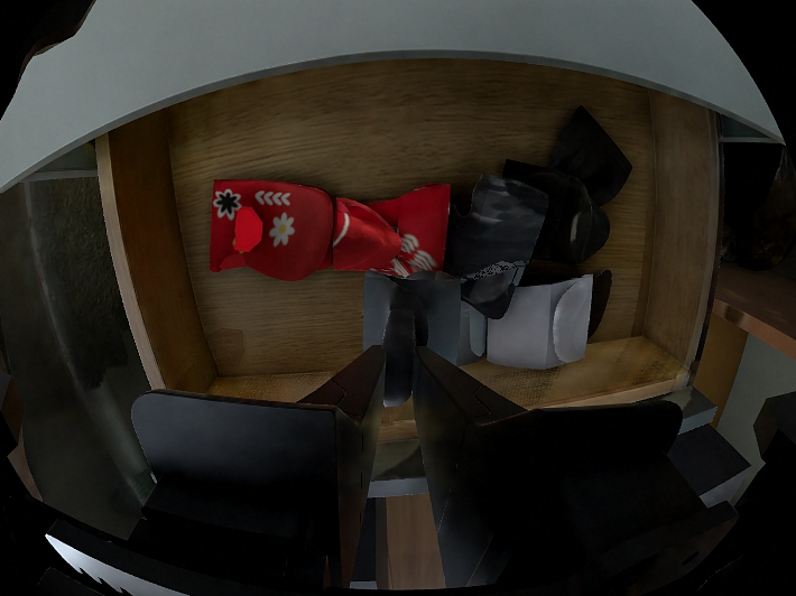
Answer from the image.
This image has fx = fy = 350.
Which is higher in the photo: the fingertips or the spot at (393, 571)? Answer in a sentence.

In the photo, the fingertips appear higher than the spot at (393, 571).

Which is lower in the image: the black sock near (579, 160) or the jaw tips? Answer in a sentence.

In the image, the jaw tips appear lower than the black sock near (579, 160).

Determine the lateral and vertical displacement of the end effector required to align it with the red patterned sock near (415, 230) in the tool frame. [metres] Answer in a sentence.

The move is 0.015 meters right and 0.030 meters up.

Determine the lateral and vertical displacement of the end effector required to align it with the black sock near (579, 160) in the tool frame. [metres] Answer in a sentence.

The move is 0.123 meters right and 0.082 meters up.

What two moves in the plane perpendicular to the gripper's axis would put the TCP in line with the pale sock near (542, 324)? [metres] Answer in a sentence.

The in-plane displacement from the gripper axis to the pale sock near (542, 324) amounts to 0.099 meters right and 0.024 meters down.

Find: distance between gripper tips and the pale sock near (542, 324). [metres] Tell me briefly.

0.138 meters.

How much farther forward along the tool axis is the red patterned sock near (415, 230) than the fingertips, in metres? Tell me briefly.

0.098 meters.

